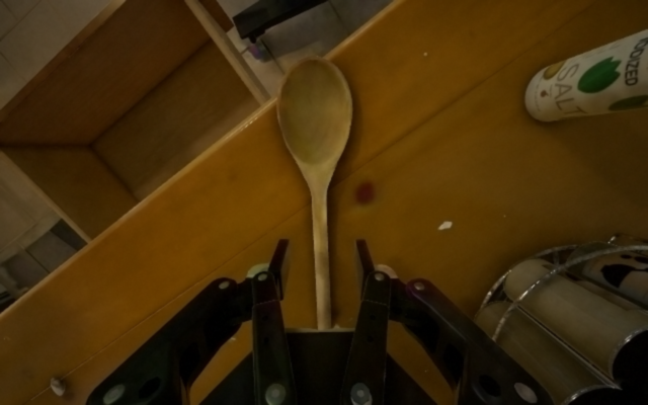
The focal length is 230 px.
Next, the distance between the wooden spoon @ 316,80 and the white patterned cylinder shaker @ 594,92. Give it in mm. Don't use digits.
one hundred sixty-eight millimetres
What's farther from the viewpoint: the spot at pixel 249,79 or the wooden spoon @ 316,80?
the spot at pixel 249,79
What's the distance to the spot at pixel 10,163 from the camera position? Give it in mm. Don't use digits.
three hundred eleven millimetres
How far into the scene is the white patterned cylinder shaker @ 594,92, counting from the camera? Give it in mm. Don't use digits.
one hundred thirty-two millimetres
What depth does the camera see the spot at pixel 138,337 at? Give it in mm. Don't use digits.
two hundred twenty-four millimetres
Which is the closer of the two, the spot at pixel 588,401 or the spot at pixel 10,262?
the spot at pixel 588,401
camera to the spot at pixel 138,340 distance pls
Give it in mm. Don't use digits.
two hundred twenty-five millimetres
